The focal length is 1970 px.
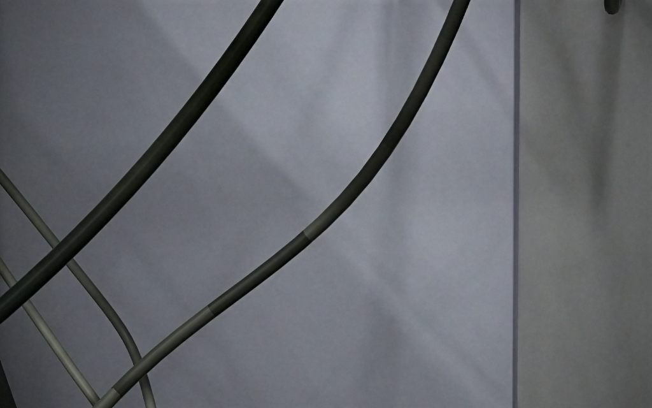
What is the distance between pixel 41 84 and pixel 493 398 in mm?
370

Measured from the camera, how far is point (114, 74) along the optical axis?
115.6 centimetres

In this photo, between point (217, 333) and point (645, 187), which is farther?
point (217, 333)

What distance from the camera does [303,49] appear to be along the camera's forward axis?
109.9cm

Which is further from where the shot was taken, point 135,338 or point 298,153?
point 135,338

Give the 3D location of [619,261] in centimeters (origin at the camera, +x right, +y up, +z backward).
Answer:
(17.4, -3.4, -117.1)

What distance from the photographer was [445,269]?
1220mm

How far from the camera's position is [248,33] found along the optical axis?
2.691ft

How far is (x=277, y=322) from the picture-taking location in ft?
4.294

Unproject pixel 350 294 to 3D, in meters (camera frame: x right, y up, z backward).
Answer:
(0.016, -0.058, -1.264)

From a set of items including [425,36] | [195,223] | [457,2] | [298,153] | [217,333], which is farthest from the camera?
[217,333]

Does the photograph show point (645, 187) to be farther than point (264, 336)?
No

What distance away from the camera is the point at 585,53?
104.6cm

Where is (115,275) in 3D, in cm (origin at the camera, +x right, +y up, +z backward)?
(-14.0, -4.7, -131.4)

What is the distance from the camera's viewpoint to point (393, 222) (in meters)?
1.197

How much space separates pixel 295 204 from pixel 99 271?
177 millimetres

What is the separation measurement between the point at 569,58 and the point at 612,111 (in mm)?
44

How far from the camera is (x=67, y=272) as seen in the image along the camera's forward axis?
1326 mm

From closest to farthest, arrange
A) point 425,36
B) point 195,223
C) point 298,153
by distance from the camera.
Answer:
point 425,36 < point 298,153 < point 195,223

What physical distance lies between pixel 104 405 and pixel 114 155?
647mm

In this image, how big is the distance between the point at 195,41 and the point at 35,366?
1.307ft

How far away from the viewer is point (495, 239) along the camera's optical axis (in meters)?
1.185

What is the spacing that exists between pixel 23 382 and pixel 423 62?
504mm
